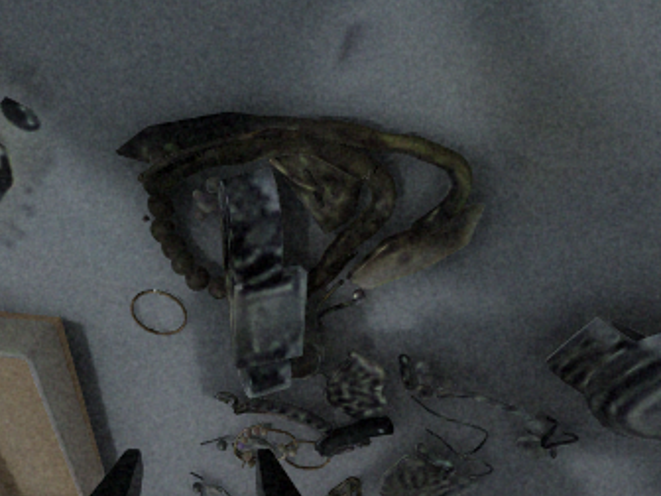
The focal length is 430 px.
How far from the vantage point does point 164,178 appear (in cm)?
11.9

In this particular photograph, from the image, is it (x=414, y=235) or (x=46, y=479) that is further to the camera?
(x=46, y=479)

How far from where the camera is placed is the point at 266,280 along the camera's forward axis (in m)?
0.127

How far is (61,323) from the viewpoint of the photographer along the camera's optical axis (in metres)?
0.153

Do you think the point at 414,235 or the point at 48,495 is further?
the point at 48,495

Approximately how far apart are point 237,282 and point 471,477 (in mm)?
151

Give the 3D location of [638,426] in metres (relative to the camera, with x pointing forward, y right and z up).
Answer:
(0.160, 0.091, -0.056)

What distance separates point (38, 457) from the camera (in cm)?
19.7

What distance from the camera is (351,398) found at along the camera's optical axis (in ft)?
0.578

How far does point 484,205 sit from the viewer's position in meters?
0.135

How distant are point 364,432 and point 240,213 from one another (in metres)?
0.109

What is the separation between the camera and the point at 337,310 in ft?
0.503

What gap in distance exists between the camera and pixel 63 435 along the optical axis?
0.529ft

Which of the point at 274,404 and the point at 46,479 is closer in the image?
the point at 274,404

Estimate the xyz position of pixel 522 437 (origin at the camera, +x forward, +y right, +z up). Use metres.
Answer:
(0.195, 0.073, -0.077)

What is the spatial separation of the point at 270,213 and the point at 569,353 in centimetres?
10.9

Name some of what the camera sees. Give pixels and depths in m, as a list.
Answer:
- earring [410, 491]: 0.214 m
- silver wristwatch [262, 292]: 0.127 m

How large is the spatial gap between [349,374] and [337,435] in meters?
0.034
